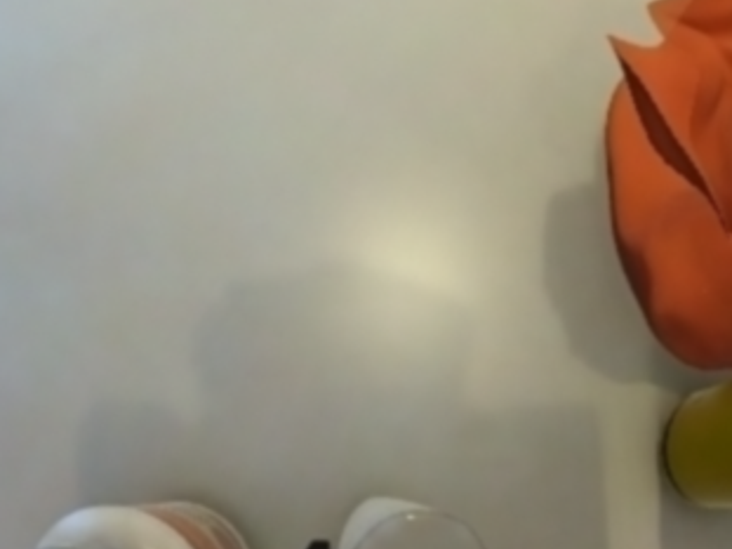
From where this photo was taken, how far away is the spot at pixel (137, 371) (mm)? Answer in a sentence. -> The distance between the lens and the spot at pixel (137, 371) is 223 mm.
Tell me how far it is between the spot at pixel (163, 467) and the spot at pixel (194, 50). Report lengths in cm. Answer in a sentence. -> A straight line from the spot at pixel (163, 467) to the spot at pixel (194, 50) would be 20 cm long.
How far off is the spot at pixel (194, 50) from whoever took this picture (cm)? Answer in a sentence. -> Looking through the camera, the spot at pixel (194, 50) is about 28 cm away.
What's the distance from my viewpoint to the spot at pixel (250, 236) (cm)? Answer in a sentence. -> The distance from the camera to the spot at pixel (250, 236) is 24 cm.
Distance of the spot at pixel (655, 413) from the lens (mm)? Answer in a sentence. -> Along the camera's viewing axis, the spot at pixel (655, 413) is 219 mm out.
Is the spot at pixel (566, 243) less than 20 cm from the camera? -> Nope.
